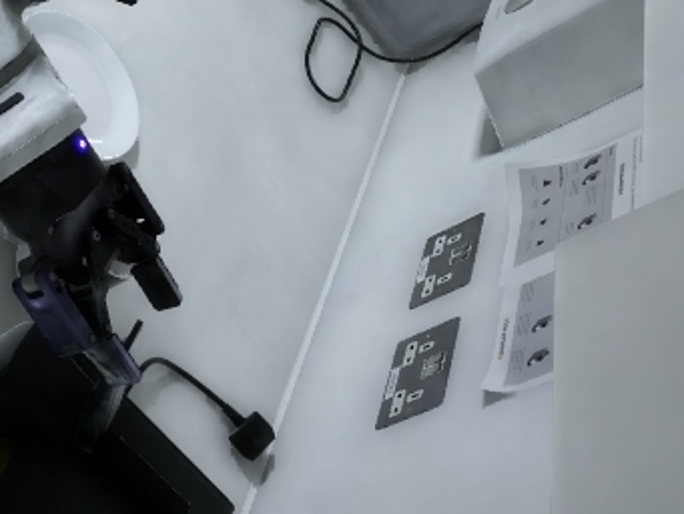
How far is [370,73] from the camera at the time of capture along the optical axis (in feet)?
6.874

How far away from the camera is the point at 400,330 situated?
1.511m

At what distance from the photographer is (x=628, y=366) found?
572 millimetres

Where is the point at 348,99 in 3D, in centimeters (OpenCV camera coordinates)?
(0.9, -24.3, 199.5)

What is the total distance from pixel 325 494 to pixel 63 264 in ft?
2.051

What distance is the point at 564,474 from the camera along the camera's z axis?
55.2cm

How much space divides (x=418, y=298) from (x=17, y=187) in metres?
0.833

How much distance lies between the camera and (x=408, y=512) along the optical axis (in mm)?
1230

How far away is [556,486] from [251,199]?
1.145m

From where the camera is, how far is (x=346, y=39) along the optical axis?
81.68 inches

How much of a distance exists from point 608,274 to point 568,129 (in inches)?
40.98

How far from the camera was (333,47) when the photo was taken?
2.029 meters

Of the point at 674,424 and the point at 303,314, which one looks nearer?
the point at 674,424

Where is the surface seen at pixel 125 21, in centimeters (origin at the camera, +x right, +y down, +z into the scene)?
(-27.1, -29.5, 159.1)

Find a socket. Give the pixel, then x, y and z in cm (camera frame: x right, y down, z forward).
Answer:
(432, 268), at (10.7, 1.2, 157.6)

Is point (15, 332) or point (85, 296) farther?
point (15, 332)

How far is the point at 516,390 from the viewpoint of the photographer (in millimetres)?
1269

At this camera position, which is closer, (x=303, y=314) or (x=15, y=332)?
(x=15, y=332)
